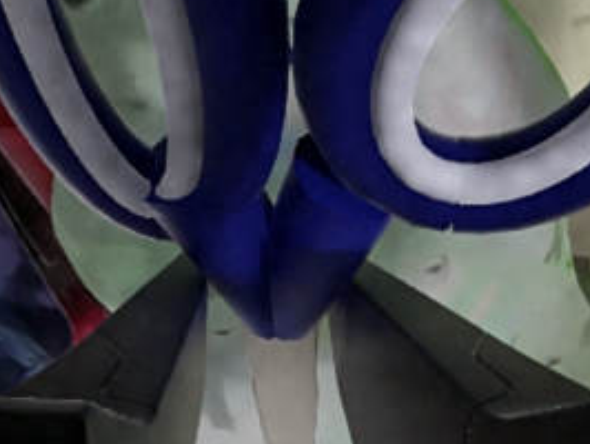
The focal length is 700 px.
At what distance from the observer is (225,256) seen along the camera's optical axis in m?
0.090

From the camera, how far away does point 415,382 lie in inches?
3.00

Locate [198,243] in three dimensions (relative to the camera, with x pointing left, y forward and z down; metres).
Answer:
(0.012, 0.087, 0.003)

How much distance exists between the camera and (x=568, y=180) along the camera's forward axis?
7.1 cm

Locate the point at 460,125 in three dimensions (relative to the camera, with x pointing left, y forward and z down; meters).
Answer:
(-0.046, 0.188, -0.026)

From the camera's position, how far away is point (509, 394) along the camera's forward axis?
2.58 inches

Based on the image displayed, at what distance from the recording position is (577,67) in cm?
27.5

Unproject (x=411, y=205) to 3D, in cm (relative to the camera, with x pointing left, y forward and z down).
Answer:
(-1.3, 7.8, -0.2)

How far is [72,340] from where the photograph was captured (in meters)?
0.298

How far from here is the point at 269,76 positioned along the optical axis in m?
0.069

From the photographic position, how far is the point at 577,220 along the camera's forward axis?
32.6 cm

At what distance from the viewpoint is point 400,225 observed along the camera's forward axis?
0.197 m

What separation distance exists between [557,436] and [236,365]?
0.181m

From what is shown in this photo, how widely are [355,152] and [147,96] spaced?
0.105m
